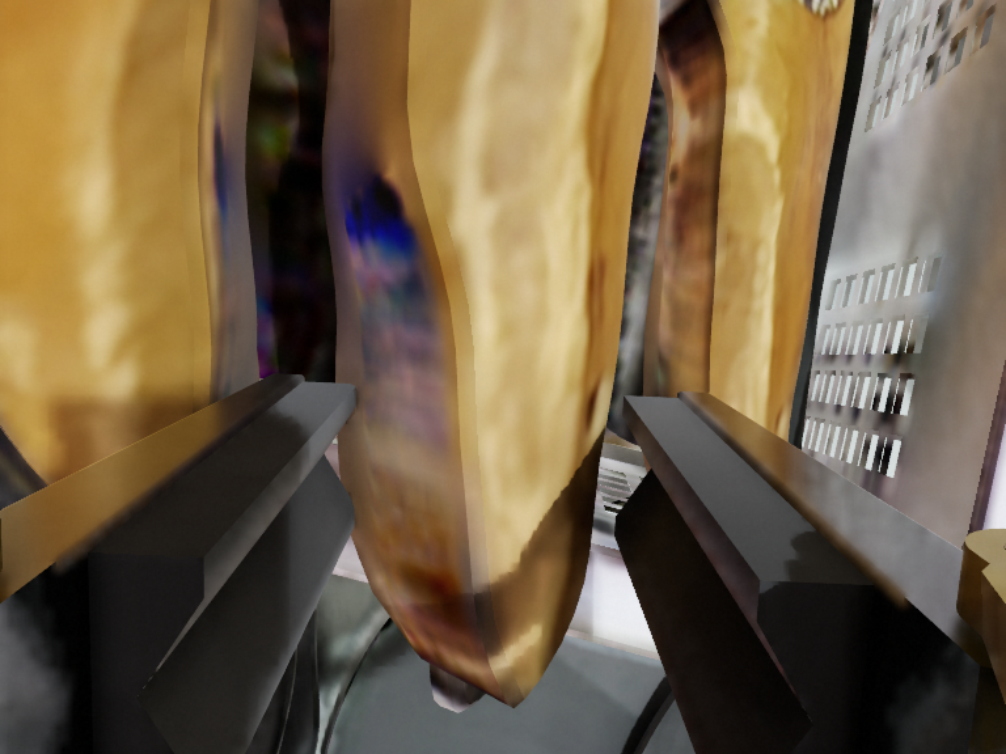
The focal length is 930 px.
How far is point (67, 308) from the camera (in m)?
0.123
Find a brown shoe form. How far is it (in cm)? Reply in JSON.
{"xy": [477, 580], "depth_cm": 10.7}
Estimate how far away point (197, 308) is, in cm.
11.5
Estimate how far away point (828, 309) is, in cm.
29.7
